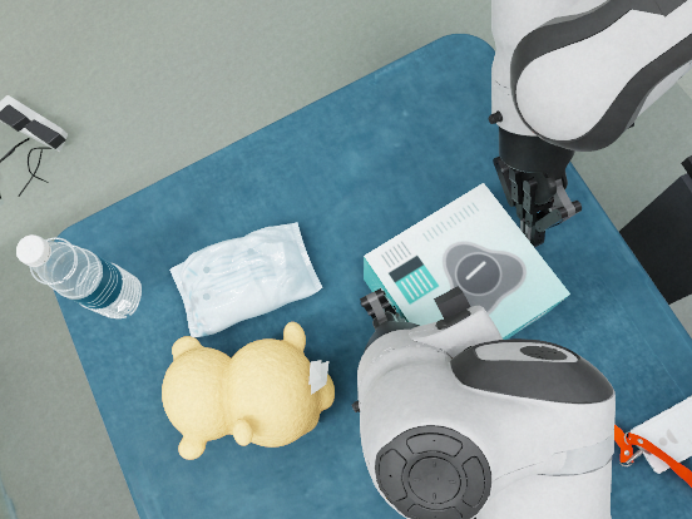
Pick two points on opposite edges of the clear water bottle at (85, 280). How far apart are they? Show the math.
Physical size ≈ 6.0 cm
Endpoints: (76, 301), (98, 256)
Size in pixels = √((98 - 76)² + (301 - 256)²) = 50 px
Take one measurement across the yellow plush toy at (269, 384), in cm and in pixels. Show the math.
Physical size ≈ 19.4 cm
Endpoints: (163, 401), (329, 376)
Size in pixels = √((329 - 163)² + (401 - 376)²) = 168 px
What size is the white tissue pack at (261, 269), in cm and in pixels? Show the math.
Physical size ≈ 17.8 cm
Endpoints: (183, 300), (306, 253)
Size in pixels = √((306 - 183)² + (300 - 253)²) = 132 px
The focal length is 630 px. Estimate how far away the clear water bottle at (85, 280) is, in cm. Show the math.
Depth = focal length × physical size / size in pixels = 630 × 6.0 / 50 = 75.6 cm
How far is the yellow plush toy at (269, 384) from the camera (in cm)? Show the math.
Depth = focal length × physical size / size in pixels = 630 × 19.4 / 168 = 72.8 cm
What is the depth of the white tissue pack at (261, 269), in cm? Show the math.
Depth = focal length × physical size / size in pixels = 630 × 17.8 / 132 = 85.0 cm
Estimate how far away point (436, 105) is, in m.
0.89
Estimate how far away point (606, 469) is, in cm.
42.9
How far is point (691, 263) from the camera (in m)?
0.89
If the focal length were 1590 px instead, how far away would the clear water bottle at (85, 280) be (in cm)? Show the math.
Depth = focal length × physical size / size in pixels = 1590 × 6.0 / 50 = 190.8 cm
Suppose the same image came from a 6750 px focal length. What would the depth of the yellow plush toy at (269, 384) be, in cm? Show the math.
Depth = focal length × physical size / size in pixels = 6750 × 19.4 / 168 = 779.5 cm
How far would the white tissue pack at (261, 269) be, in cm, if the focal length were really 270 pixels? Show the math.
Depth = focal length × physical size / size in pixels = 270 × 17.8 / 132 = 36.4 cm
